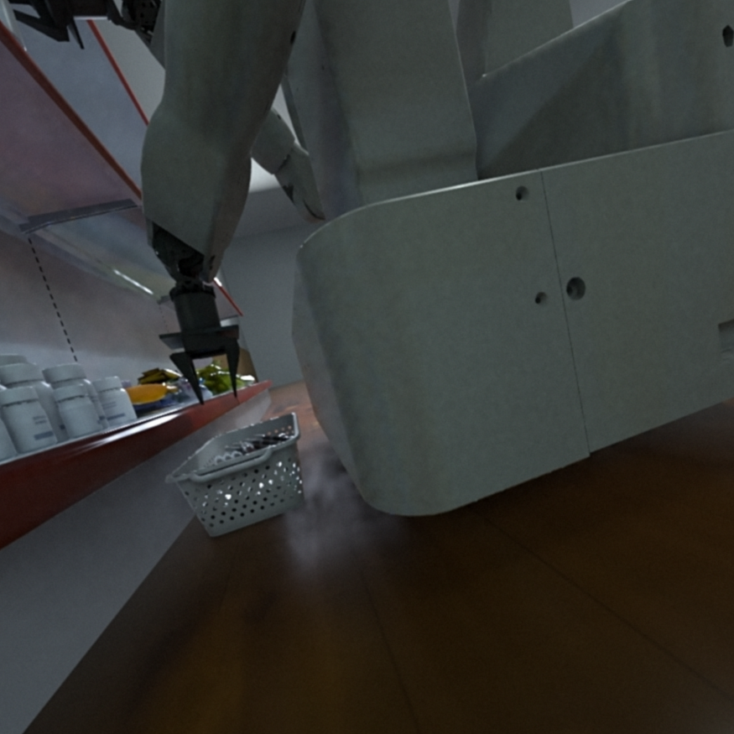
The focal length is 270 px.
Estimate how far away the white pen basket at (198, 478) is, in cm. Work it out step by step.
Actual size ≈ 14.9 cm
Edges: (185, 497), (299, 456)
Size in pixels = √((299 - 185)² + (497 - 456)²) = 121 px
Distance from the camera = focal length · actual size / size in pixels = 270 · 14.9 / 121 = 33.2 cm
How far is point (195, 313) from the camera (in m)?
0.38
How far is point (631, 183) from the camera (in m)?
0.17
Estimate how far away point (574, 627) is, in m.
0.15
